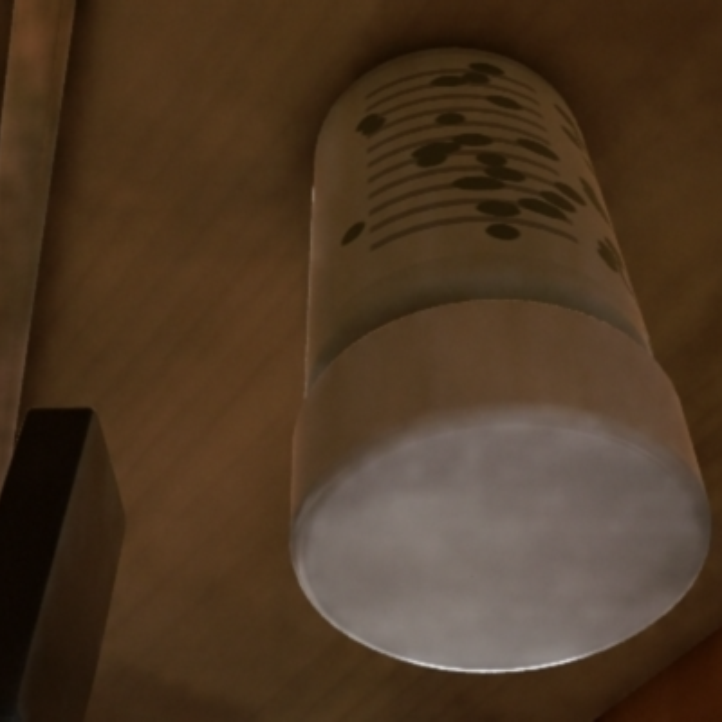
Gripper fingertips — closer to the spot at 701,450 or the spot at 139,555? spot at 701,450
